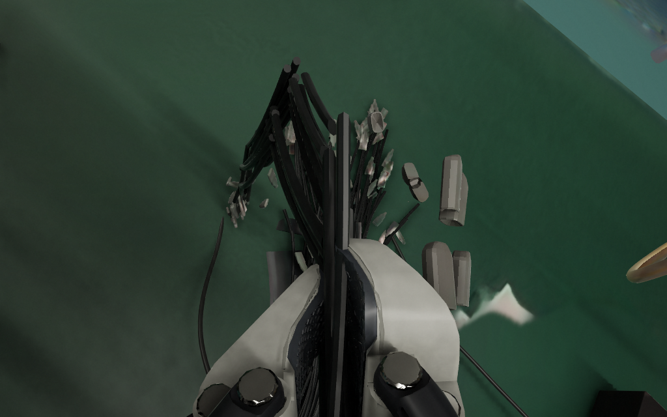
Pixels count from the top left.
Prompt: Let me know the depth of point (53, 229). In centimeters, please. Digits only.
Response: 35.8

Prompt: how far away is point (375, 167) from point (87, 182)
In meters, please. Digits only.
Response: 0.304

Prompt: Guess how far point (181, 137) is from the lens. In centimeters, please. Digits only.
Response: 43.1

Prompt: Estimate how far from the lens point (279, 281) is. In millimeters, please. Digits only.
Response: 402

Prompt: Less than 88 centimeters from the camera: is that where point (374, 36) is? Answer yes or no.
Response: yes

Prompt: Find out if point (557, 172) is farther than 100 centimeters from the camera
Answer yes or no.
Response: no

